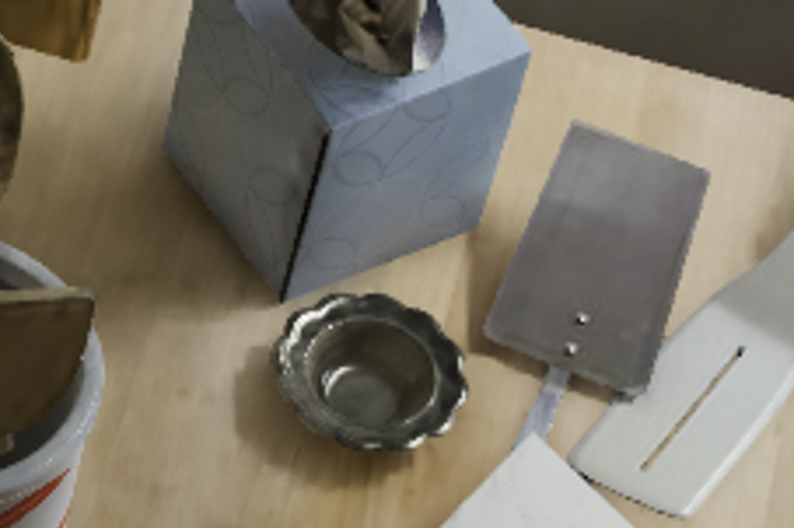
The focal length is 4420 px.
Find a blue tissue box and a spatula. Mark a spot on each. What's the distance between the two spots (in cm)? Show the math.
Blue tissue box: pixel (309, 197), depth ≈ 203.0 cm
Spatula: pixel (690, 473), depth ≈ 206.8 cm
Offset in the image plane ≈ 21.9 cm
Depth offset = 206.8 - 203.0 = 3.8 cm
Total distance = √(offset in the image plane² + depth offset²) = √(21.9² + 3.8²) = 22.2 cm
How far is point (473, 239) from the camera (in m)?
2.14
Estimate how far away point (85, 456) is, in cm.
202.4
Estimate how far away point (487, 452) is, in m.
2.06
